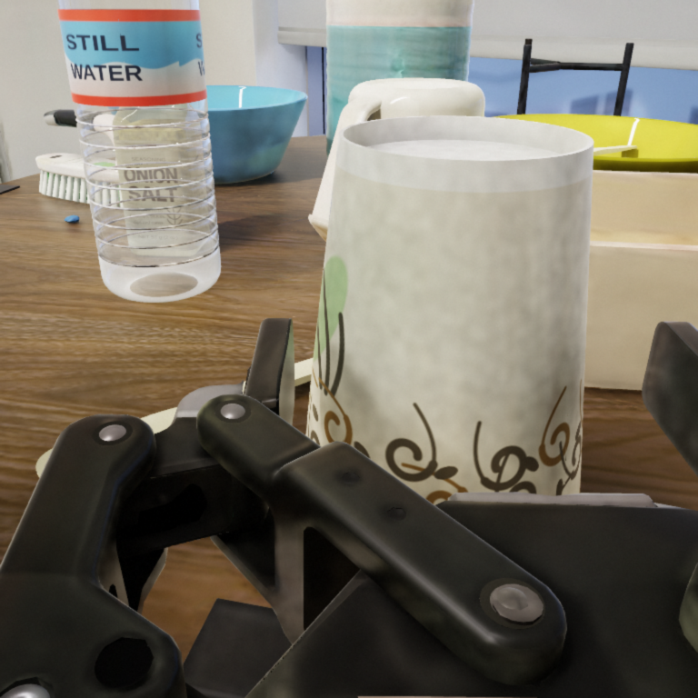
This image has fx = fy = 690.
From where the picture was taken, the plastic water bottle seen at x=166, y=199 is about 13.0in away.
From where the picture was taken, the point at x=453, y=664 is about 2.9in away.
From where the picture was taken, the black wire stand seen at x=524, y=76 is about 22.9in away.
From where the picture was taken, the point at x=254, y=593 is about 7.2in away.
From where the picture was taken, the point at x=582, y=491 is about 8.8in away.
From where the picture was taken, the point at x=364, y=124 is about 6.8in away.
